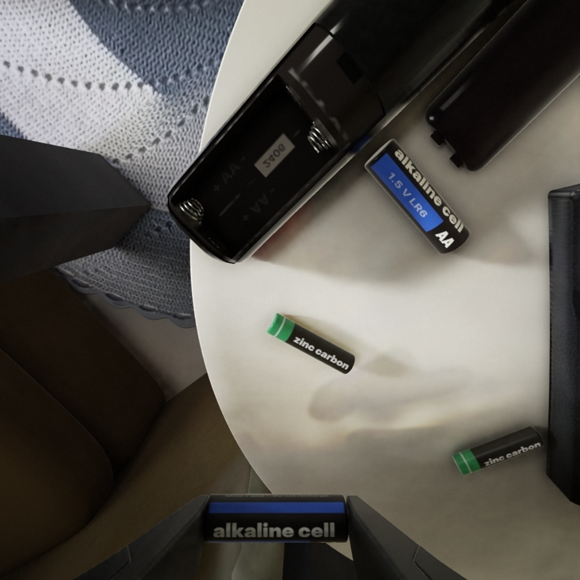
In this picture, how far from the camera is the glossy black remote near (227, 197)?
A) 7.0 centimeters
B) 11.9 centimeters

B) 11.9 centimeters

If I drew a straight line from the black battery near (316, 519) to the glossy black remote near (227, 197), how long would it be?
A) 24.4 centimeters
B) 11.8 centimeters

B) 11.8 centimeters

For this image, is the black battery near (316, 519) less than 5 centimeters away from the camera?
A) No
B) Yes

A) No

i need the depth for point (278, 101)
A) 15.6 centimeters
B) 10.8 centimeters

B) 10.8 centimeters

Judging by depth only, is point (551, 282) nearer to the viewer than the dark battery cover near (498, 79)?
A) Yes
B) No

B) No

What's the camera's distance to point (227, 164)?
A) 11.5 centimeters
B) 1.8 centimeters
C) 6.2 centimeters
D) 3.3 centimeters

A) 11.5 centimeters

